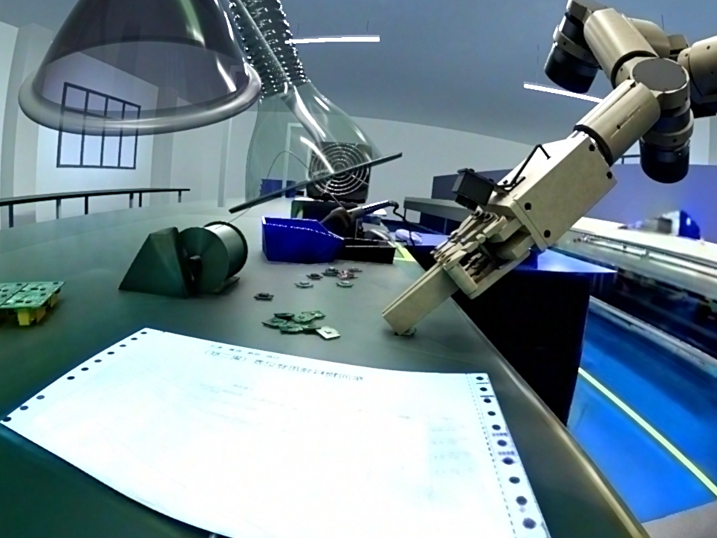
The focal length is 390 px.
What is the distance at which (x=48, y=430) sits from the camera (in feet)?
0.395

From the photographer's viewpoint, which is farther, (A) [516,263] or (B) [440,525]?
(A) [516,263]

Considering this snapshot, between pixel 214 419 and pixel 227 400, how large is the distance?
1.8 centimetres

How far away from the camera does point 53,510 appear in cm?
8.4

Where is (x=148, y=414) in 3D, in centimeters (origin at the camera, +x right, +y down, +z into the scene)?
(-9.5, 6.4, 15.1)

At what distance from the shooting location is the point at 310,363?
227 millimetres

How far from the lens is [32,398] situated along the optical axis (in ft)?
0.451

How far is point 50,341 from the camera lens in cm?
20.3

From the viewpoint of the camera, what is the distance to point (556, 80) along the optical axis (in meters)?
0.492

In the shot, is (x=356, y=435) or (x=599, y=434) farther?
(x=599, y=434)

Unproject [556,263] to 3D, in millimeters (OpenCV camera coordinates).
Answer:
(519, -22, 943)

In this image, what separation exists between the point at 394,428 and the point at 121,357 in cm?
16.2

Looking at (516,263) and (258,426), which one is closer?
(258,426)

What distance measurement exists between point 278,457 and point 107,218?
1122mm

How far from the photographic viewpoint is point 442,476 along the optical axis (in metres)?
0.135

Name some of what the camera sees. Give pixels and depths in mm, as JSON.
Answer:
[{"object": "blue parts bin", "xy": [299, 232], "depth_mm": 524}, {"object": "clear fume hood", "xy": [117, 74], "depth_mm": 167}, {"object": "white paper sheet", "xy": [349, 435], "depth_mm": 156}, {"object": "clear cover", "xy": [284, 155], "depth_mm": 320}, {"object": "solder holder", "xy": [160, 265], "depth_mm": 318}]

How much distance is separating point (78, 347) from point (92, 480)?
13.2 cm

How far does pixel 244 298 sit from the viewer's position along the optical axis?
348mm
